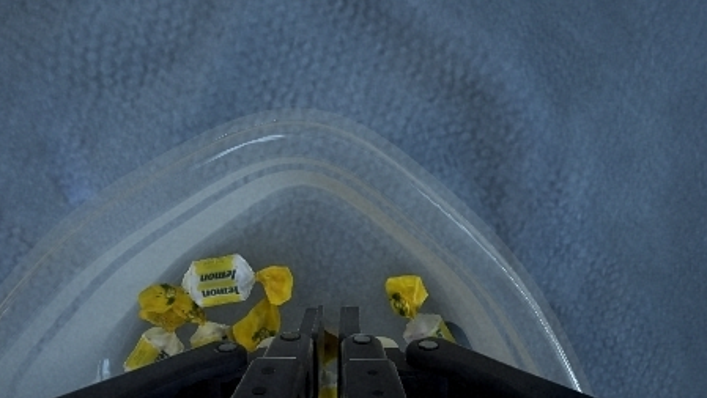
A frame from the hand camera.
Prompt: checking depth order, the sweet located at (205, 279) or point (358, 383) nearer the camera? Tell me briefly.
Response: point (358, 383)

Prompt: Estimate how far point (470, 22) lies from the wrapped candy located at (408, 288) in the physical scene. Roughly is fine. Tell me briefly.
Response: Around 4 inches, point to point.

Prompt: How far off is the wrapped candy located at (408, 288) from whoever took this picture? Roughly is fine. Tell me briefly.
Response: Depth: 6 inches.

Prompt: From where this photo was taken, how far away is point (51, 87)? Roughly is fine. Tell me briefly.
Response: Estimated at 6 inches.

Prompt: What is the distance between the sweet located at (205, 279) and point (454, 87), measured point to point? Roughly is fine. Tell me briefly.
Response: roughly 4 inches

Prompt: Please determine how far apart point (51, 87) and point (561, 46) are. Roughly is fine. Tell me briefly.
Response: That's roughly 7 inches.

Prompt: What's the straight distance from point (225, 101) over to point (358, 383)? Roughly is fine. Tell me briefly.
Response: Somewhere around 5 inches.

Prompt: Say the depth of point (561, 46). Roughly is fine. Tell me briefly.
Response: I'd say 6 inches.

